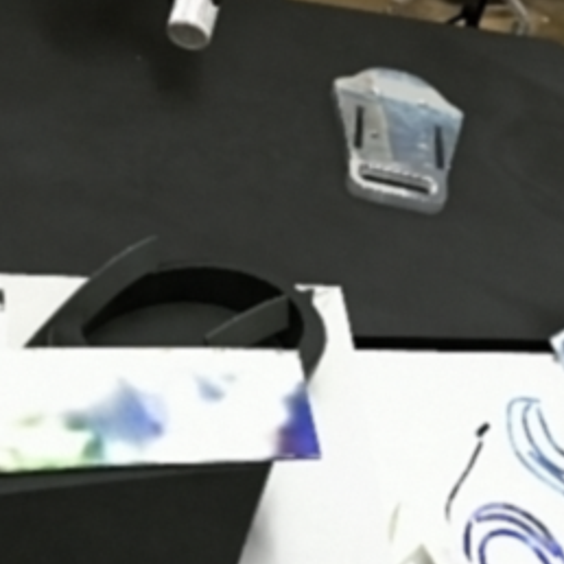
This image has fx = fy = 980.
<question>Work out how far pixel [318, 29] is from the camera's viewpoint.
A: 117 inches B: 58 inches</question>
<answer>B</answer>
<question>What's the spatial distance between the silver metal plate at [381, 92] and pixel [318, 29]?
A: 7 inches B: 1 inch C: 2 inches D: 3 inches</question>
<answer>A</answer>
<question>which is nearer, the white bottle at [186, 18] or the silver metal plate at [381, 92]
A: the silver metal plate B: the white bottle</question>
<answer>B</answer>
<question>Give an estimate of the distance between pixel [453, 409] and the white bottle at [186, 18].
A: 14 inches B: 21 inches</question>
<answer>B</answer>
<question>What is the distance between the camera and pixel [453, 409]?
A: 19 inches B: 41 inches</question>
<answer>B</answer>
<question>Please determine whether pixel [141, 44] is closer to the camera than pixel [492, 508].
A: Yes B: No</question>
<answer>B</answer>
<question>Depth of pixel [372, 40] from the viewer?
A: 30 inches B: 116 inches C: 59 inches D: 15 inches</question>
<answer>C</answer>
